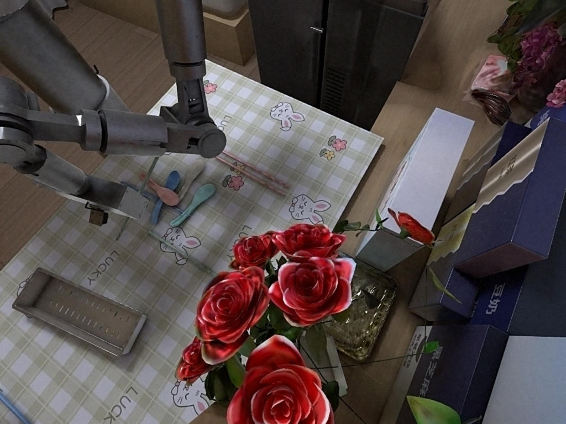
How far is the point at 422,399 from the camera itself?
0.271 meters

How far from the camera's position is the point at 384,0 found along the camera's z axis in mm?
726

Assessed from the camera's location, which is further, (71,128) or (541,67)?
(541,67)

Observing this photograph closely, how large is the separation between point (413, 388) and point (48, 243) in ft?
2.850

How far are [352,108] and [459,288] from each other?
2.564 feet

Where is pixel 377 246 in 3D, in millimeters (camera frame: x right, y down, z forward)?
(181, 66, 568)

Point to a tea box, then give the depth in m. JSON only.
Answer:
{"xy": [514, 182], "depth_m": 0.442}

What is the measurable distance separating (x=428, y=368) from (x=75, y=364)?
699 mm

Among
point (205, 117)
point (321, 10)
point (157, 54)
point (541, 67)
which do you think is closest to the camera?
point (205, 117)

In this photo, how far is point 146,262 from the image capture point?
0.701m

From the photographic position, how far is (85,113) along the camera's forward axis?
17.02 inches

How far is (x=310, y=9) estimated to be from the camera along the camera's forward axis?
839mm

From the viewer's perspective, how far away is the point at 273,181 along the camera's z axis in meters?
0.761

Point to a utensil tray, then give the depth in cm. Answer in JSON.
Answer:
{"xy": [47, 283], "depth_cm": 69.5}

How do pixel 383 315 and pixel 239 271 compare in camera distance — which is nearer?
pixel 239 271

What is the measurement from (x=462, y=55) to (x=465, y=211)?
0.598m

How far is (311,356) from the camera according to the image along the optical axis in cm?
50.7

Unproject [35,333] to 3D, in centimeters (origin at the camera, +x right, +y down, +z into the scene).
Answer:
(-55.1, 27.0, 65.6)

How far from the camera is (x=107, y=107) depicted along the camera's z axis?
30.27 inches
